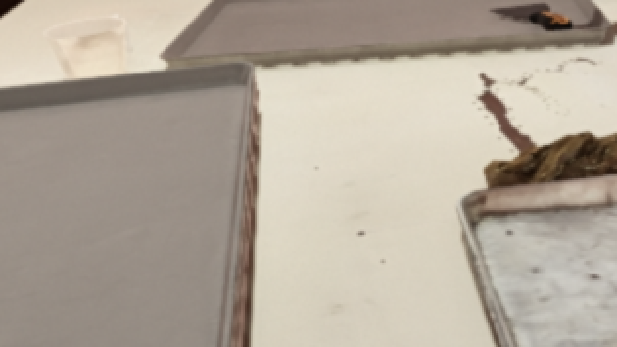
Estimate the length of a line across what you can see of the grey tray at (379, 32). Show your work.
Physical span ≈ 68.3 cm
Opposite edges: (182, 30), (595, 3)
Span in pixels = √((595 − 182)² + (30 − 3)²) = 414 px
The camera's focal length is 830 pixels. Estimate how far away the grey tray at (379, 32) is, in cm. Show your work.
Depth = focal length × physical span / span in pixels = 830 × 68.3 / 414 = 136.9 cm
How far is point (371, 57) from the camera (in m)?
1.20
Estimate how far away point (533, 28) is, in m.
1.27
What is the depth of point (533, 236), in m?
0.69
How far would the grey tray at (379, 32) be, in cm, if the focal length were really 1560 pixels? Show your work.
Depth = focal length × physical span / span in pixels = 1560 × 68.3 / 414 = 257.4 cm
